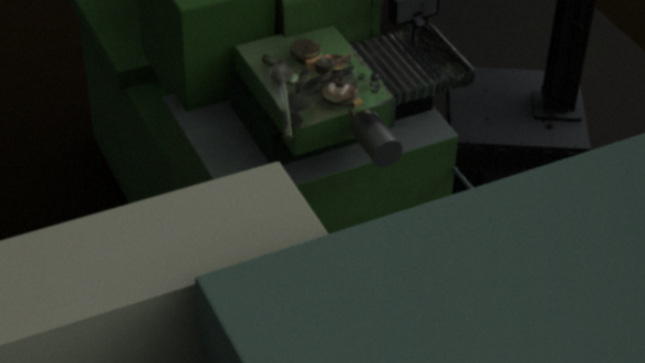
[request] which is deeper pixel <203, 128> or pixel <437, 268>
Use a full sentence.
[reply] Of pixel <203, 128> and pixel <437, 268>, the more remote from the camera is pixel <203, 128>.
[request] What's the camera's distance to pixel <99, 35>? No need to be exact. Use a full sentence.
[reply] The z-distance from the camera to pixel <99, 35> is 4.7 metres.
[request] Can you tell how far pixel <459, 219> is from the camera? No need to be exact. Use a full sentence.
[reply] Seen from the camera, pixel <459, 219> lies at a depth of 2.6 metres.
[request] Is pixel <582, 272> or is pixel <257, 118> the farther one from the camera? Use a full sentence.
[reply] As for pixel <582, 272> and pixel <257, 118>, the farther away is pixel <257, 118>.
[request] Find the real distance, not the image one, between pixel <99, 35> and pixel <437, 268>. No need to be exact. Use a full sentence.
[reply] Pixel <437, 268> lies at a distance from pixel <99, 35> of about 2.6 metres.
